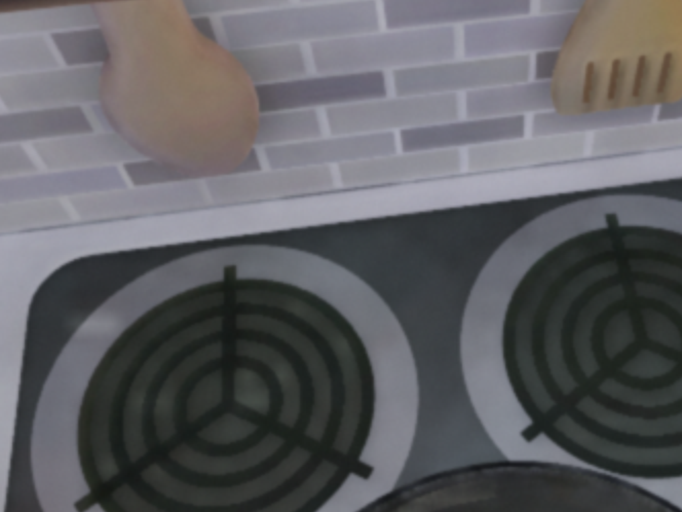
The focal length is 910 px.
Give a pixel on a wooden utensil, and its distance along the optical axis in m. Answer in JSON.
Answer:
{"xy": [202, 87], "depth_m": 0.269}

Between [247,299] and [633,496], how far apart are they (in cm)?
16.1

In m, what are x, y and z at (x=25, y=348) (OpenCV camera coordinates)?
(-0.099, 0.030, 0.311)

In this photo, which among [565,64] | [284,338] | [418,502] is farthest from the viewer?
[284,338]

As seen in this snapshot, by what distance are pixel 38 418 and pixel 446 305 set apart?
0.427 feet

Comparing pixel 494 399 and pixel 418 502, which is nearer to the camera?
pixel 418 502

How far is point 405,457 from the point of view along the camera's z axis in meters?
0.272

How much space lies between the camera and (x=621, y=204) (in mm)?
309

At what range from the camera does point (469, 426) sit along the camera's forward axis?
0.274 meters

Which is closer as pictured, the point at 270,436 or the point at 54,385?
the point at 270,436

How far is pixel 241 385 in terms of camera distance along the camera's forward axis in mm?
293

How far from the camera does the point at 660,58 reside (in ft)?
0.881

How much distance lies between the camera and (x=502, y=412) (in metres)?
0.275

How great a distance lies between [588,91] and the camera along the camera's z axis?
27.9 centimetres

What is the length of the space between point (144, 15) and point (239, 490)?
5.32 inches

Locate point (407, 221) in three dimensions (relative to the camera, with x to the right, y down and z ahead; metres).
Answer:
(0.024, -0.012, 0.318)

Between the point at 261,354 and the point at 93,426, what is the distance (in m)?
0.054

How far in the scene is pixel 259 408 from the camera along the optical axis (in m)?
0.288
